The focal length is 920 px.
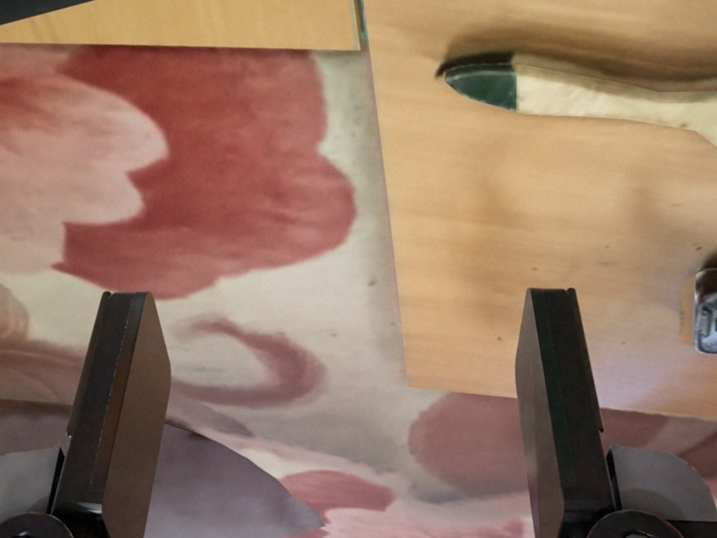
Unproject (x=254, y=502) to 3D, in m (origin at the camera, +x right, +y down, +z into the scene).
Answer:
(-0.091, 0.203, 0.801)

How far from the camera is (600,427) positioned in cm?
11.6

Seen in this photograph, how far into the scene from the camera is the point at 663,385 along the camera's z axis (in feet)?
1.760

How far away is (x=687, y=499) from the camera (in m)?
0.111

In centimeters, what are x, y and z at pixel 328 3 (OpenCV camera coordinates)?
(-1.2, -10.5, 36.2)

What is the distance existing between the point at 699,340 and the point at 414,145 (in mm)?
182

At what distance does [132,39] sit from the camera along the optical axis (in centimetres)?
39.6

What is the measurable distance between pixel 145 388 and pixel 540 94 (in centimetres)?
26.9

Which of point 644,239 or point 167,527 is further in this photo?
point 167,527

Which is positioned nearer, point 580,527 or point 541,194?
point 580,527

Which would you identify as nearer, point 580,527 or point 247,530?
point 580,527

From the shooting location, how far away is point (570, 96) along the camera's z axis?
0.363 meters

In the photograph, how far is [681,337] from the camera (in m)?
0.494

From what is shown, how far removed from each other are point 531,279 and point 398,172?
0.328 ft

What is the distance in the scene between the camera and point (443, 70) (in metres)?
0.377

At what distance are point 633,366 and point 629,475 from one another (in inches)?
17.03

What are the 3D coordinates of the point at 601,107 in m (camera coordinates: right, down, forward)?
(0.097, -0.064, 0.364)

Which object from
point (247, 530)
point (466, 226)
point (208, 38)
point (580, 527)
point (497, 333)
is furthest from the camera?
point (247, 530)

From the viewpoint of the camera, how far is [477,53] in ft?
1.204

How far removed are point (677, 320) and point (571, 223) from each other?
0.094m

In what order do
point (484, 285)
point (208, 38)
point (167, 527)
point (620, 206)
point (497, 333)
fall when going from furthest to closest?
1. point (167, 527)
2. point (497, 333)
3. point (484, 285)
4. point (620, 206)
5. point (208, 38)

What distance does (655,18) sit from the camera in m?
0.337
